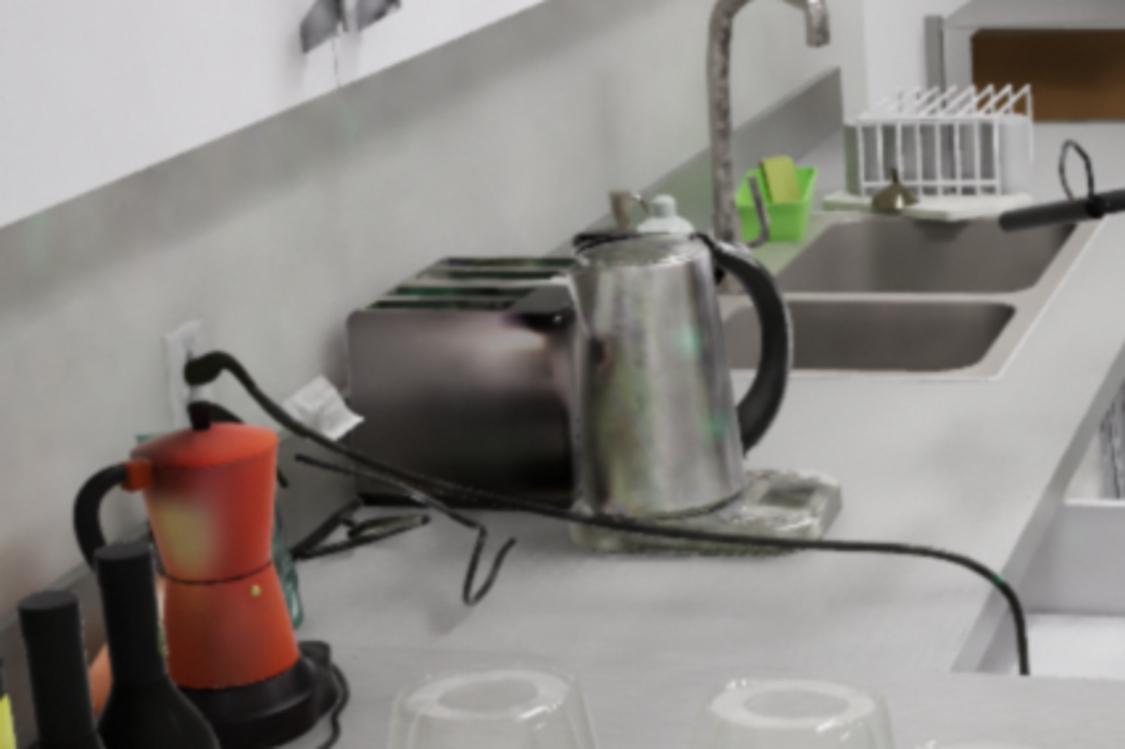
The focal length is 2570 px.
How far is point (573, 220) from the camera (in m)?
3.003
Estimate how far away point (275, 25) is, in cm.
155.3
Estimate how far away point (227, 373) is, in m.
2.197
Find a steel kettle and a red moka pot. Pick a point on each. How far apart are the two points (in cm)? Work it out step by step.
Steel kettle: pixel (675, 352), depth: about 218.5 cm
Red moka pot: pixel (219, 526), depth: about 181.6 cm
Offset in the image plane: about 32.6 cm
Depth offset = 218.5 - 181.6 = 36.9 cm
Distance = sqrt(offset in the image plane^2 + depth offset^2) = sqrt(32.6^2 + 36.9^2) = 49.2 cm
